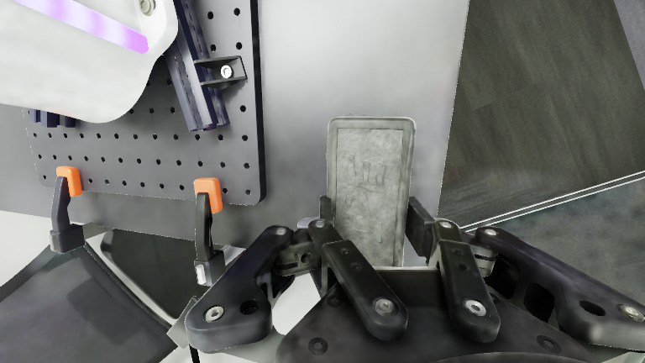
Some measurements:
Question: Which is the more distant of the surface at (175, 18) and the surface at (81, 260)? Format: JSON
Answer: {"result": "surface at (81, 260)"}

Question: What's the camera depth reading for the surface at (160, 241) (inches)? Format: JSON
Answer: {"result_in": 38.2}

Question: For this photo, is the surface at (434, 174) or the surface at (490, 87) closer to the camera? Format: JSON
Answer: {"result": "surface at (434, 174)"}

Question: Need depth of the surface at (392, 92) from the camera. In inches, please. Format: JSON
Answer: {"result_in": 8.0}

Question: From the camera, how far is the surface at (412, 23) (inches)? Format: JSON
Answer: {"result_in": 7.5}

Question: Give the 3D distance separating the surface at (434, 174) and the surface at (81, 260). In inches, please. Format: JSON
Answer: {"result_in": 51.6}

